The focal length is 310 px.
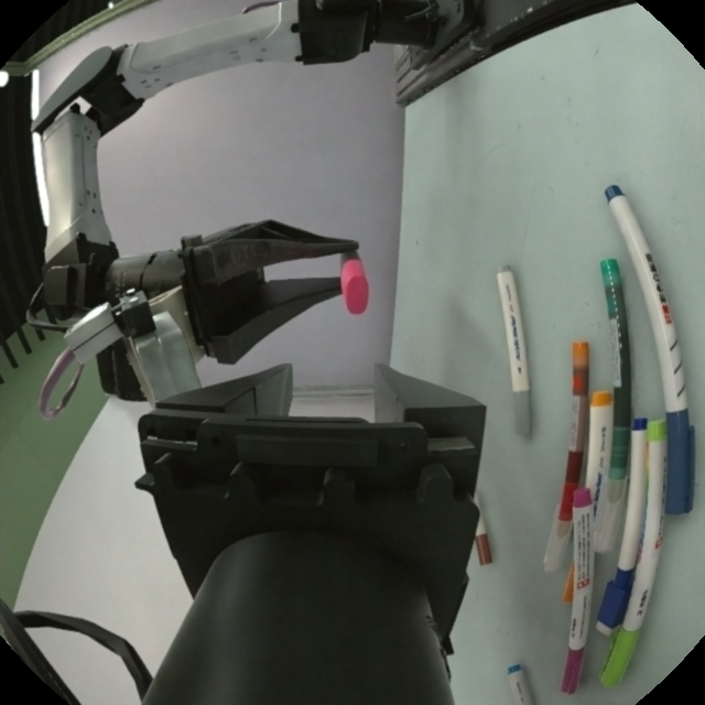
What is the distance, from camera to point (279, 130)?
0.505 metres

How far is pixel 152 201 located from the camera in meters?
0.553

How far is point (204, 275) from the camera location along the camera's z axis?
0.157 m

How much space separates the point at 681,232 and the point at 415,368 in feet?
1.503

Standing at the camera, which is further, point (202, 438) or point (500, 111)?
point (500, 111)

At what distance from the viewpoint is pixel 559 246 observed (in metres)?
0.150

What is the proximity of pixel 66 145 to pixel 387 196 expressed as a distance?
22.93 inches

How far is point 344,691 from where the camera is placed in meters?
0.022

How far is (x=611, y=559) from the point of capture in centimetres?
9.3

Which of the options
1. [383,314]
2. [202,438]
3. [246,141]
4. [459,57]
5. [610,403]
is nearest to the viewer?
[202,438]

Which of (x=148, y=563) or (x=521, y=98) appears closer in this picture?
(x=521, y=98)

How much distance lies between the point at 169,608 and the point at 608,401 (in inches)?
27.96

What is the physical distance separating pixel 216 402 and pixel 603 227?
0.598 ft

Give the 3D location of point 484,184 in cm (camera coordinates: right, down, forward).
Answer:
(11.7, -14.9, 23.1)

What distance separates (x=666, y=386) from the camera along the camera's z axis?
0.074m

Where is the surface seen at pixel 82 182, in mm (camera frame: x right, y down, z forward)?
(-265, -167, 189)

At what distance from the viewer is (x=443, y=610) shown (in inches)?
2.40
